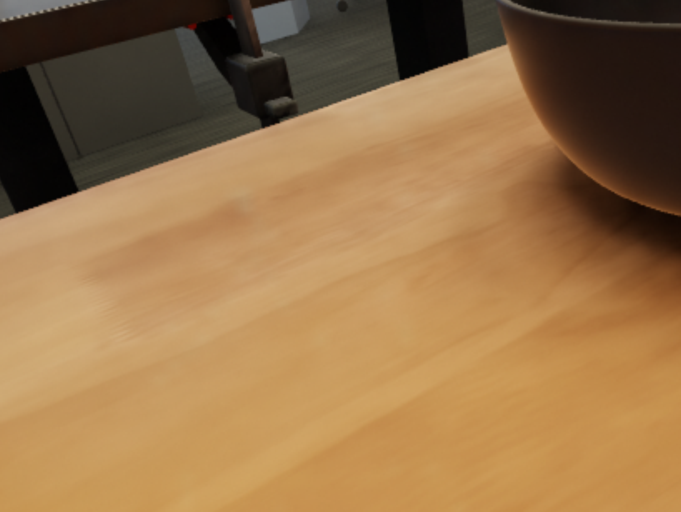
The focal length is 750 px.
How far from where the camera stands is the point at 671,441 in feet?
0.46

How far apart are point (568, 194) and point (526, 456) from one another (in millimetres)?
123

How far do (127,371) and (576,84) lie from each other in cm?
13.9

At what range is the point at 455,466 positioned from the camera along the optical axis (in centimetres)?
14.9

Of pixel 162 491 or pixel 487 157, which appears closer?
pixel 162 491

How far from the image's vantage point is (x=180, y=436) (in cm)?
17.9

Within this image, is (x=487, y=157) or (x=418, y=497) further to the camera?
(x=487, y=157)

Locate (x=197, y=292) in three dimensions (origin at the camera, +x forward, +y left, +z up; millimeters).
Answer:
(240, 43, -12)

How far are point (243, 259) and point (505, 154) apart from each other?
10.8cm

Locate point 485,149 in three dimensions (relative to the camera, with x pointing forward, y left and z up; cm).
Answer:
(29.6, -5.8, 4.2)

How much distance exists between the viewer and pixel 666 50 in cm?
16.1

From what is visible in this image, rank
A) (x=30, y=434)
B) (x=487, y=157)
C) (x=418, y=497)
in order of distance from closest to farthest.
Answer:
1. (x=418, y=497)
2. (x=30, y=434)
3. (x=487, y=157)

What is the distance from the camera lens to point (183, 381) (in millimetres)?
199

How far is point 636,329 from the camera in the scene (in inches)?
6.86

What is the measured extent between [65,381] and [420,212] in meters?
0.12

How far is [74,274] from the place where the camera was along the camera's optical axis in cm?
27.2

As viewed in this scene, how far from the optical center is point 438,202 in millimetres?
262

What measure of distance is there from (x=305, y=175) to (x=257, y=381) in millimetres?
134

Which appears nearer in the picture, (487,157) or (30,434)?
(30,434)

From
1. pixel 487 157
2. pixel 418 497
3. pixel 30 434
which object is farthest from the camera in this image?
pixel 487 157

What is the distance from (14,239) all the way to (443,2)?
0.65 meters

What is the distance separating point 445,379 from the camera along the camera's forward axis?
0.572 ft

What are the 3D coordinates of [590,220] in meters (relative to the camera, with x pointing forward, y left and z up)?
(0.227, -0.078, 0.011)
